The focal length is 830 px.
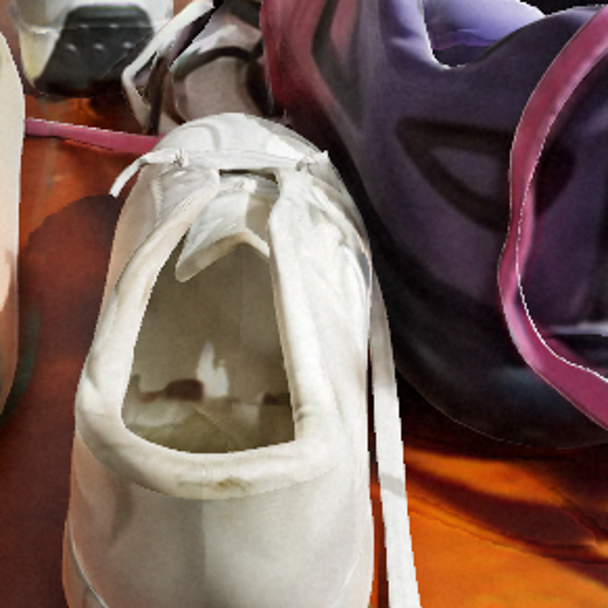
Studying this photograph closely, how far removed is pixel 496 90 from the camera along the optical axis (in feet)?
0.648

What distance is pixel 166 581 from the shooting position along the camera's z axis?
144mm

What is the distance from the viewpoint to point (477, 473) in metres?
0.224

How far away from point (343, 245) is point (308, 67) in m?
0.130

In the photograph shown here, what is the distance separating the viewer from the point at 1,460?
21.2 cm

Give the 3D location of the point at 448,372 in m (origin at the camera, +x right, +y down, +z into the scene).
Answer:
(0.037, 0.017, 0.222)

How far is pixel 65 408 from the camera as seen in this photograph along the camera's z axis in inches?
8.91

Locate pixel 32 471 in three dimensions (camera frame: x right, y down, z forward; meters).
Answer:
(-0.069, 0.041, 0.211)

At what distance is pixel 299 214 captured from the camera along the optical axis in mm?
181

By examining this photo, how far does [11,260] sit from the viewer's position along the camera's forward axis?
0.248 meters

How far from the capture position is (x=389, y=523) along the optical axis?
0.678 ft

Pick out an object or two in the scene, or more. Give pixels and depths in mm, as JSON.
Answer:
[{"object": "white sneaker", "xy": [207, 395], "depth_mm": 206}, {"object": "pink purple sneaker", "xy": [481, 145], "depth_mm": 203}]
